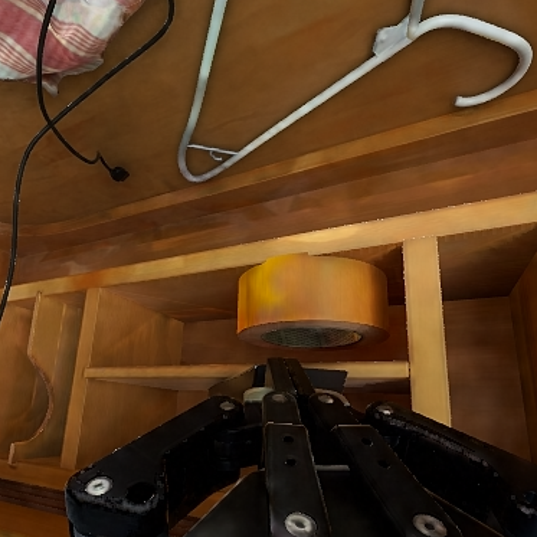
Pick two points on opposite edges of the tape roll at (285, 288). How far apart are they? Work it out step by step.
True size ≈ 10.8 cm
Opposite edges: (237, 301), (386, 301)
Apparent size = 386 - 237 = 149 px
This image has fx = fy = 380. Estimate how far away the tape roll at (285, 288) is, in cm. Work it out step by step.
Depth = focal length * true size / apparent size = 380 * 10.8 / 149 = 27.5 cm
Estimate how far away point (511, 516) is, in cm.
8.7
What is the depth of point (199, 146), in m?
0.379
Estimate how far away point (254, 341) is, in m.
0.327
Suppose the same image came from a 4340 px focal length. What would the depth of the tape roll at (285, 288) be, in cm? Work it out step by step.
Depth = focal length * true size / apparent size = 4340 * 10.8 / 149 = 314.6 cm
